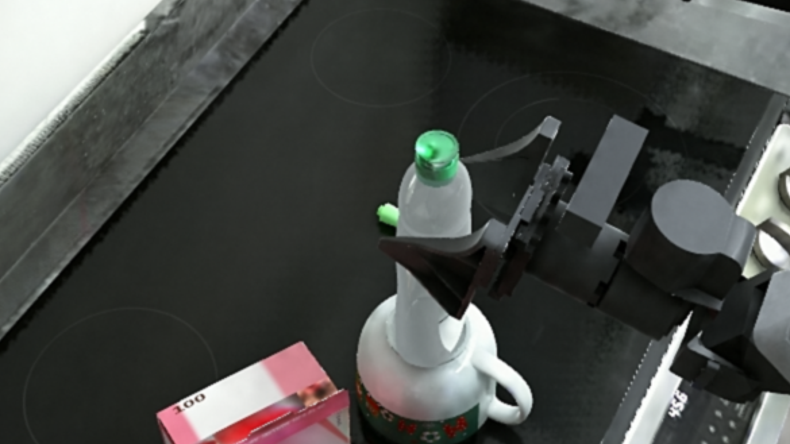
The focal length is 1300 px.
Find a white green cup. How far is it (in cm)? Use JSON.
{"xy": [409, 397], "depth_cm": 104.6}
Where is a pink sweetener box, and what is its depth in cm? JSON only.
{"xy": [288, 425], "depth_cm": 92.4}
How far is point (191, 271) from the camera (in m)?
1.22
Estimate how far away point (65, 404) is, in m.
1.13
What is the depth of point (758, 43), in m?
1.41
